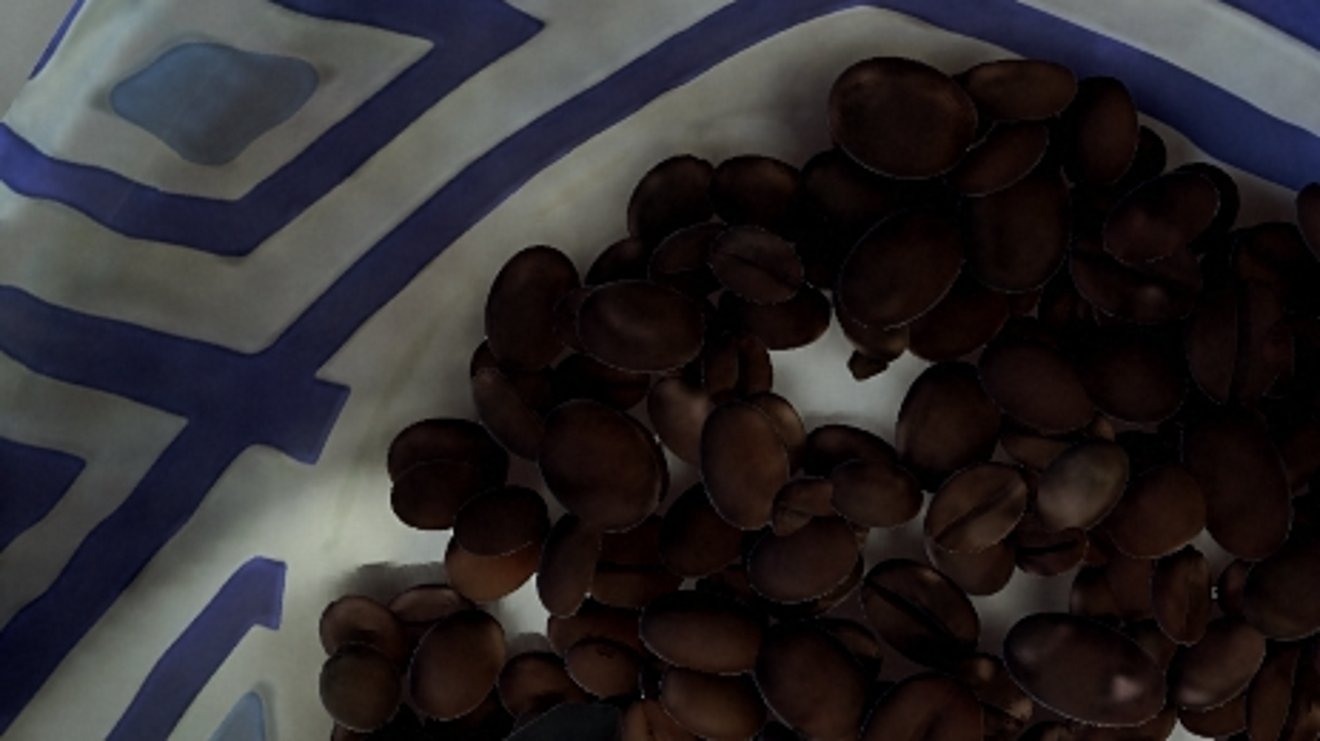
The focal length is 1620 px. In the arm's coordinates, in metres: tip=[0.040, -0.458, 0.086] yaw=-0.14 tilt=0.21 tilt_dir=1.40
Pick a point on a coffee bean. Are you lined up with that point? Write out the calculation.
Coffee bean: pixel (805, 574)
Spot straight below the gripper: (895, 714)
Gap right in the picture ≈ -0.008 m
Gap up in the picture ≈ 0.011 m
Picture right, in the arm's axes = (cos(yaw), sin(yaw)) = (cos(-0.14), sin(-0.14)) = (0.990, -0.140)
Picture up, in the arm's axes = (-sin(yaw), cos(yaw)) = (0.140, 0.990)
Move = gap right × picture right + gap up × picture up = -0.008 × (0.990, -0.140) + 0.011 × (0.140, 0.990) = (-0.006, 0.012) m
Goal = tip + move = (0.040, -0.458) + (-0.006, 0.012) = (0.034, -0.446) m
Length of the move = √((-0.006)² + 0.012²) = 0.013 m
Lined up (within 0.02 m)? 0.013 < 0.02, so yes
